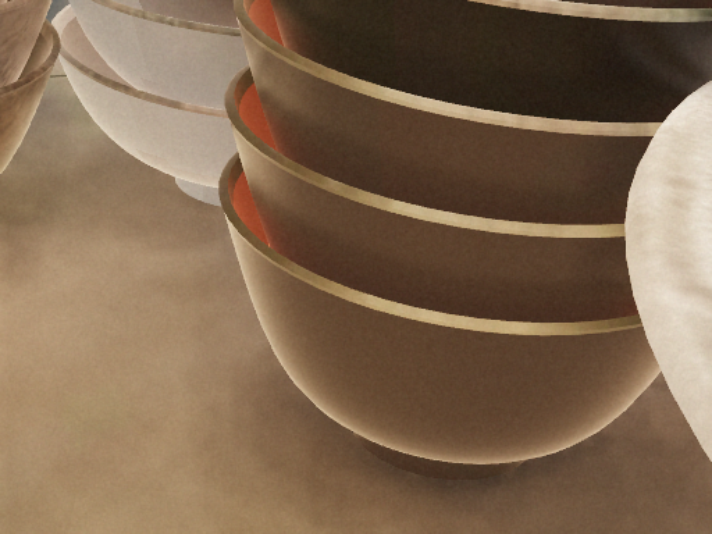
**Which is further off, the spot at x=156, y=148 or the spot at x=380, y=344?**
spot at x=156, y=148

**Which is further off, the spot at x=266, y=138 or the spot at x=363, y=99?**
spot at x=266, y=138

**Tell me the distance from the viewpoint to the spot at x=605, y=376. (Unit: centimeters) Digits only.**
28.4

